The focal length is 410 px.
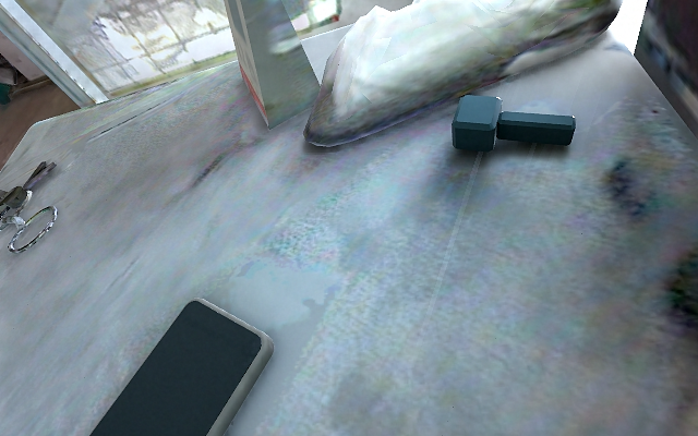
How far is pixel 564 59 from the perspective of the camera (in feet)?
1.026

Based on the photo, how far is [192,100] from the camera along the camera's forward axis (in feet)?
1.498

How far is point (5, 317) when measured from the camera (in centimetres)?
34.1

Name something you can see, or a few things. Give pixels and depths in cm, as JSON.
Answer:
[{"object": "upright rectangular packet", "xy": [284, 85], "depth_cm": 35.6}, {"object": "metal keys", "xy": [24, 196], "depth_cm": 44.0}, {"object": "smartphone", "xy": [200, 371], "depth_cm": 24.0}]

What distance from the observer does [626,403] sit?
179 millimetres

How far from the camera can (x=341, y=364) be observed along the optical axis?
229 millimetres

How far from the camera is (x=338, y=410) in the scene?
0.215 metres

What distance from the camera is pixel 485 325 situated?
0.217m

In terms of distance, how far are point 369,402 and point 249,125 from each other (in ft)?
0.918

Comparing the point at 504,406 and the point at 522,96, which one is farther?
the point at 522,96

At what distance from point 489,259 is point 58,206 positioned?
419 millimetres

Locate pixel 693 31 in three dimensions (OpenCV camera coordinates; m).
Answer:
(0.217, -0.118, 0.258)

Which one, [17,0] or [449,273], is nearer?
[449,273]

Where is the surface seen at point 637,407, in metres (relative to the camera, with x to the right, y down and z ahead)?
(0.125, 0.082, 0.177)

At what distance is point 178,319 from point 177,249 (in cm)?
7.6

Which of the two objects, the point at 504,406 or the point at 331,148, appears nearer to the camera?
the point at 504,406

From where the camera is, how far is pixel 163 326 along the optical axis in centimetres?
28.4

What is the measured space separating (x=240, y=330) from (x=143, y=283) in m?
0.115
